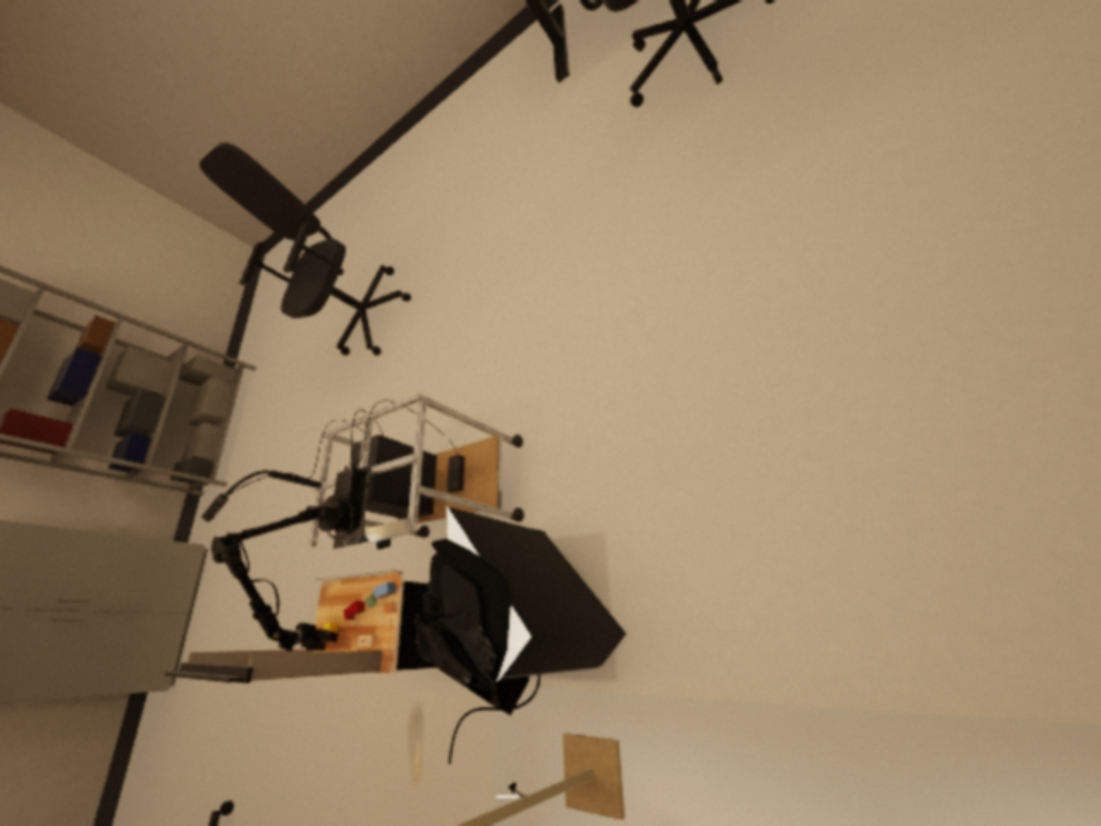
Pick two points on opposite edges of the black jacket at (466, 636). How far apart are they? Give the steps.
Physical size ≈ 26.3 cm
Edge pixels: (442, 672), (505, 578)
Size in the image = √((505 - 442)² + (672 - 578)²) = 113 px
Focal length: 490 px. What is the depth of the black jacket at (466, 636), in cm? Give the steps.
Depth = focal length × physical size / size in the image = 490 × 26.3 / 113 = 114.0 cm
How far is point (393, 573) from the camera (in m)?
1.406
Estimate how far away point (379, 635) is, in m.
1.358
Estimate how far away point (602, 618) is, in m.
1.455
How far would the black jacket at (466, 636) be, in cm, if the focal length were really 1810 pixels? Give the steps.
Depth = focal length × physical size / size in the image = 1810 × 26.3 / 113 = 421.3 cm
